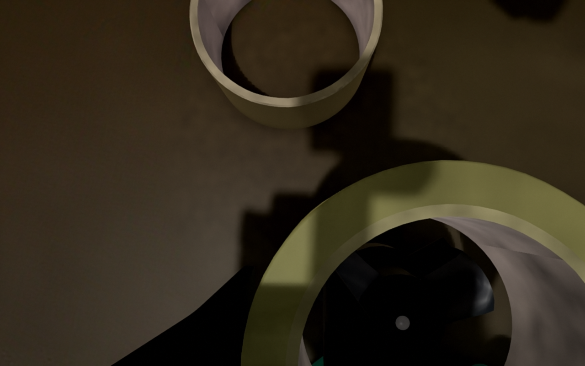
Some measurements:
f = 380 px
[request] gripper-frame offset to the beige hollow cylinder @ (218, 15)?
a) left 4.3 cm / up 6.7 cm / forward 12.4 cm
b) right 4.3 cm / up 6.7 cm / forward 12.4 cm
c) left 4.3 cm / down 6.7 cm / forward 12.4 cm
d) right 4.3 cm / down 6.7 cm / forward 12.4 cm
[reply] a)
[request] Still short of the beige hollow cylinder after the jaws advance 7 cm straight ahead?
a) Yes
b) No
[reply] a)
